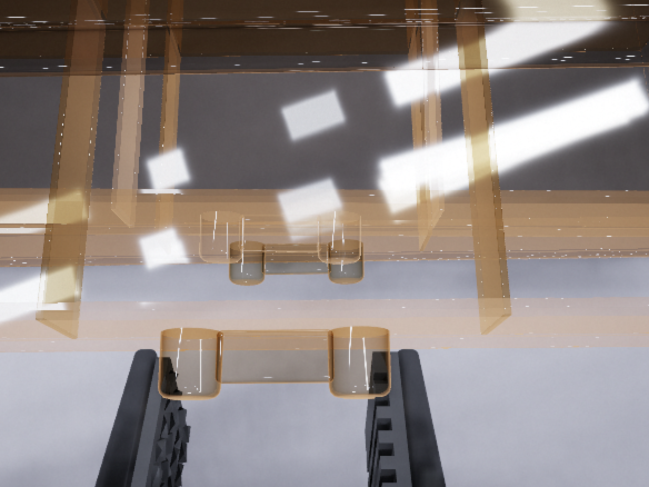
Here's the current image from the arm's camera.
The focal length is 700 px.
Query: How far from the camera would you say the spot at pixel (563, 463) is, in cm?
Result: 18.5 cm
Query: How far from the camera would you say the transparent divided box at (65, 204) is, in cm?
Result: 11.5 cm
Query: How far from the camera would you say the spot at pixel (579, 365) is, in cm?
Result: 19.3 cm
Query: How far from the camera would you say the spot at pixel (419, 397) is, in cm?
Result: 10.4 cm
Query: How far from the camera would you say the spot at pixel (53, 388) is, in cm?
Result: 18.9 cm
